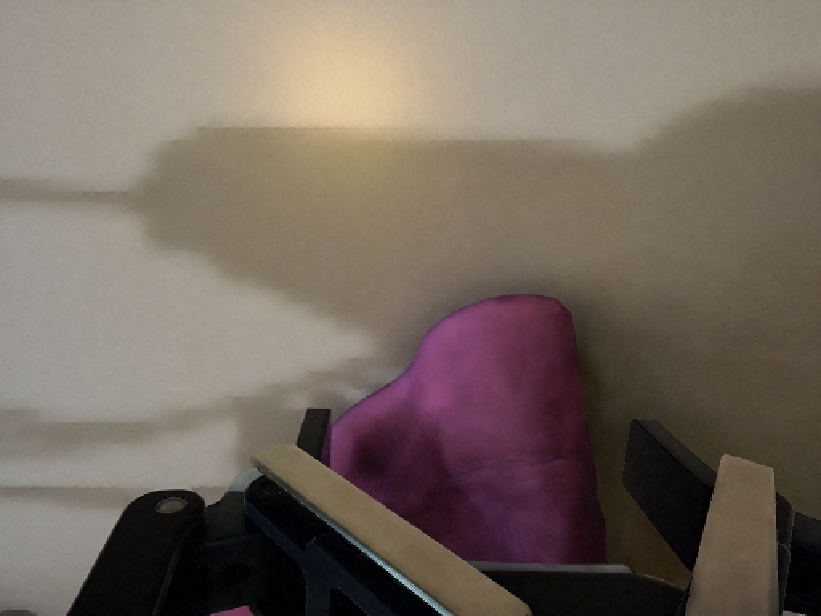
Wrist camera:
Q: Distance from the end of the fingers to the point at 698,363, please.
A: About 0.07 m
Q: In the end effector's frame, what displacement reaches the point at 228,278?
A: Left: 0.07 m, up: 0.05 m and forward: 0.01 m
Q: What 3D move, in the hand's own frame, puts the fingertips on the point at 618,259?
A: Right: 0.04 m, up: 0.05 m and forward: 0.01 m
